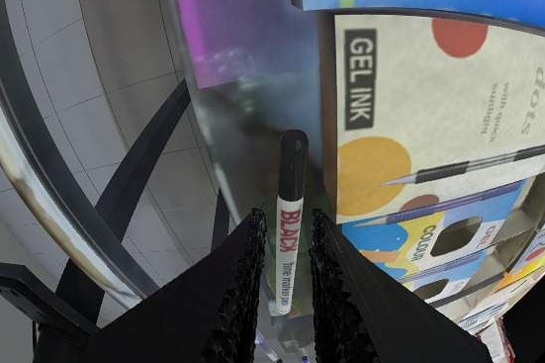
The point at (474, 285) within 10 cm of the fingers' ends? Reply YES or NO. NO
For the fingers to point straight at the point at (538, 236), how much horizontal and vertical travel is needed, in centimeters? right: 18.6 cm; down: 5.0 cm
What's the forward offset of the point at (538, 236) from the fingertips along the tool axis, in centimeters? 1.4 cm
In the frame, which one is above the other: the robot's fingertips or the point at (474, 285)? the robot's fingertips
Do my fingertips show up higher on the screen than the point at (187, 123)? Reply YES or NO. NO
